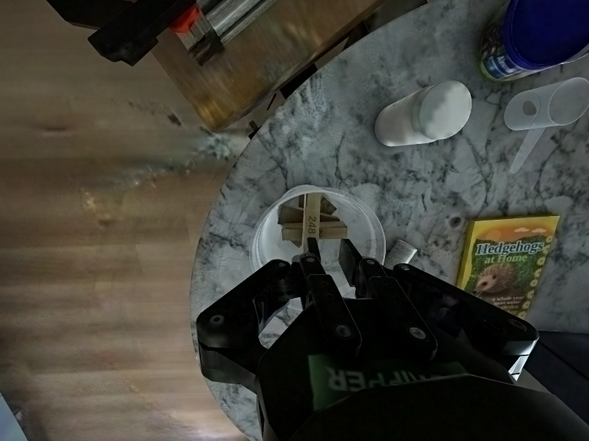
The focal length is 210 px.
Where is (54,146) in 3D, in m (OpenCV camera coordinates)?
(-1.113, -0.344, 0.953)

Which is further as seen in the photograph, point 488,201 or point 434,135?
point 488,201

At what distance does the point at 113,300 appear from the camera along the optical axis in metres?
1.209

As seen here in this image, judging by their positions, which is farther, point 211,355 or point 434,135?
point 434,135

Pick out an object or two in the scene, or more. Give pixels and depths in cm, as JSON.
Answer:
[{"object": "wooden block", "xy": [287, 217], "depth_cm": 25.7}, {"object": "white pill bottle", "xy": [393, 118], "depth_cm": 22.1}, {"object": "small clear cup", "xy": [569, 93], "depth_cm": 23.8}]

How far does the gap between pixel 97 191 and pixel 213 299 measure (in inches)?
43.74

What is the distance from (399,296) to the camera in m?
0.088

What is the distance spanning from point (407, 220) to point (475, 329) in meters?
0.256

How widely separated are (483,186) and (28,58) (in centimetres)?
161.0

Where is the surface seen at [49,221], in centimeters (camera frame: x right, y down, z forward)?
(-126.4, 0.6, 105.9)

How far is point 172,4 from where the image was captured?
194 millimetres

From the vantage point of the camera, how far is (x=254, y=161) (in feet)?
0.924

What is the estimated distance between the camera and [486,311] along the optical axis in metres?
0.087

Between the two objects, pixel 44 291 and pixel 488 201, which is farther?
pixel 44 291

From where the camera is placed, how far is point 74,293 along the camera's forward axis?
1.189 m

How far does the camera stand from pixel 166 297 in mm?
1212

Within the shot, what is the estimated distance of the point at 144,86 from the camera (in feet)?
2.923

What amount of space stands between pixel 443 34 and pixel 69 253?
169.7 cm
